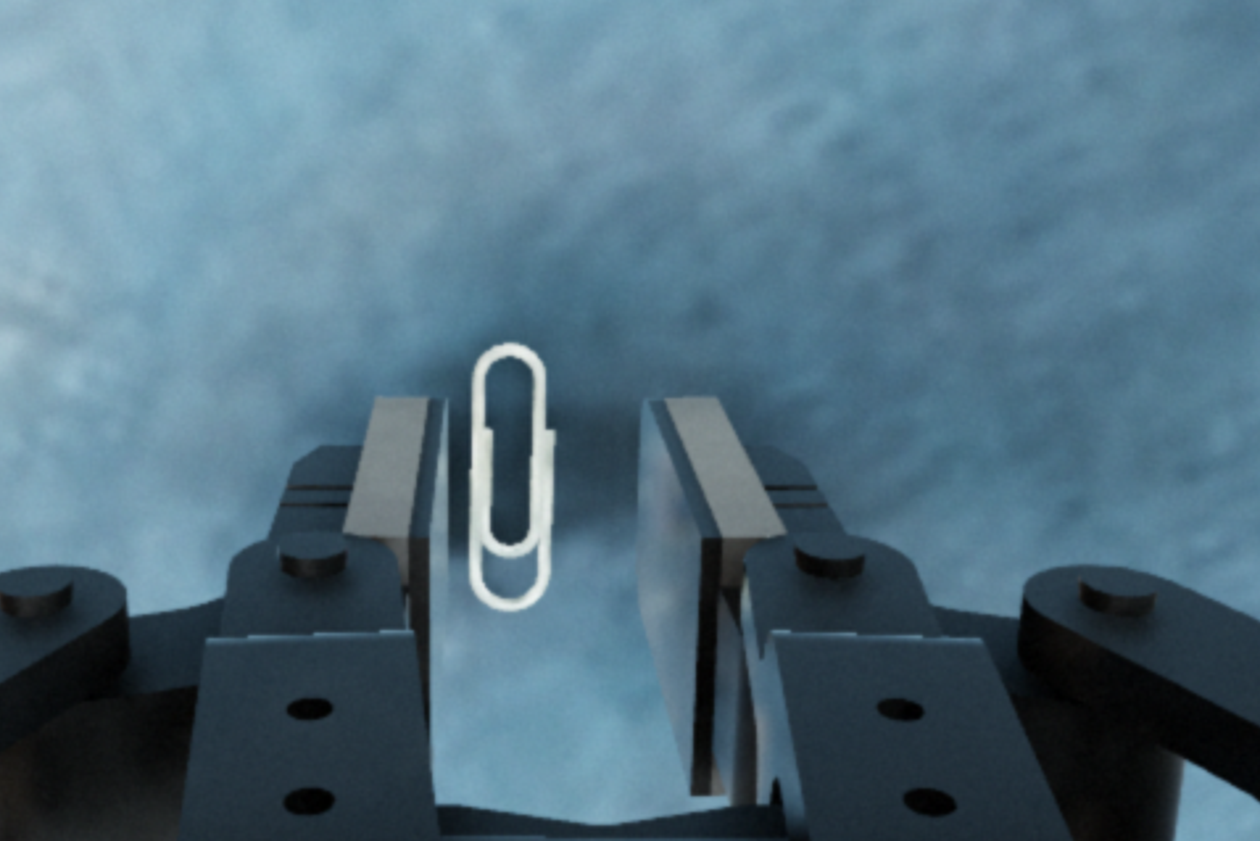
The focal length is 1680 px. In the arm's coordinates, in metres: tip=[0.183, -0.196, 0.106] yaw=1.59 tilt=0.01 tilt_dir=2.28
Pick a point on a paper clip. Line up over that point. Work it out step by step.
Paper clip: at (541, 475)
Spot straight below the gripper: (540, 475)
Gap right in the picture ≈ 0.000 m
Gap up in the picture ≈ 0.000 m
Picture right, in the arm's axes = (cos(yaw), sin(yaw)) = (cos(1.59), sin(1.59)) = (-0.019, 1.000)
Picture up, in the arm's axes = (-sin(yaw), cos(yaw)) = (-1.000, -0.019)
Move = gap right × picture right + gap up × picture up = 0.000 × (-0.019, 1.000) + 0.000 × (-1.000, -0.019) = (0.000, 0.000) m
Target = tip + move = (0.183, -0.196) + (0.000, 0.000) = (0.183, -0.196) m
Length of the move = √(0.000² + 0.000²) = 0.000 m
Lined up to begin with (within 0.02 m)? 0.000 < 0.02, so yes
